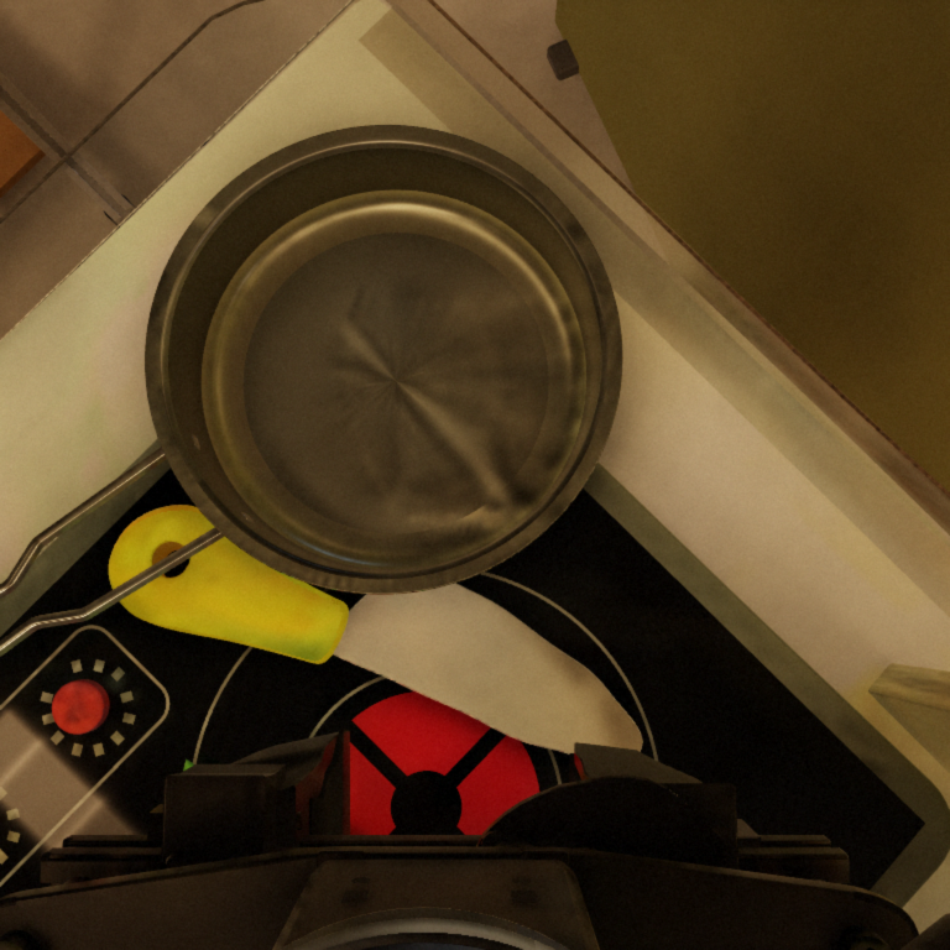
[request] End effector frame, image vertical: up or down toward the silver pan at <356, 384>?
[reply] Up.
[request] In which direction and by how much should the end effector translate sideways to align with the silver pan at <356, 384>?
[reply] Left: 2.4 cm.
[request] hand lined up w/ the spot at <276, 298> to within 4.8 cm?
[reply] Nope.
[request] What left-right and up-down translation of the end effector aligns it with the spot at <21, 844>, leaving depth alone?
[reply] Left: 9.9 cm, then down: 2.3 cm.
